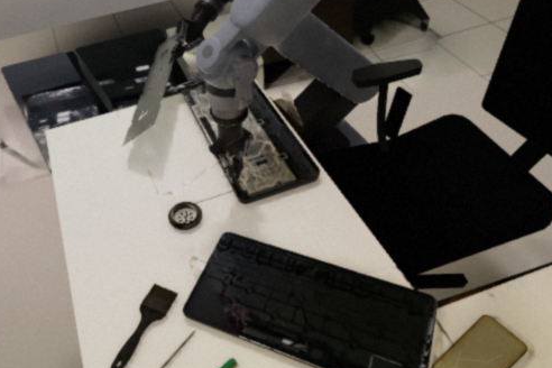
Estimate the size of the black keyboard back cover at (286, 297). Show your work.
Physical size ≈ 41.6 cm
Edges: (205, 266), (430, 354)
Size in pixels = √((430 − 205)² + (354 − 266)²) = 242 px
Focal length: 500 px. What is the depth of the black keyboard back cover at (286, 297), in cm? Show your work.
Depth = focal length × physical size ÷ size in pixels = 500 × 41.6 ÷ 242 = 86.0 cm
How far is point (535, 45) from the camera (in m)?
1.301
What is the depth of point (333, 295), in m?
0.896
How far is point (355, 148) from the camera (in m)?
1.555
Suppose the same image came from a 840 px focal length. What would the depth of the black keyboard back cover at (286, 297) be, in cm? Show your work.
Depth = focal length × physical size ÷ size in pixels = 840 × 41.6 ÷ 242 = 144.4 cm
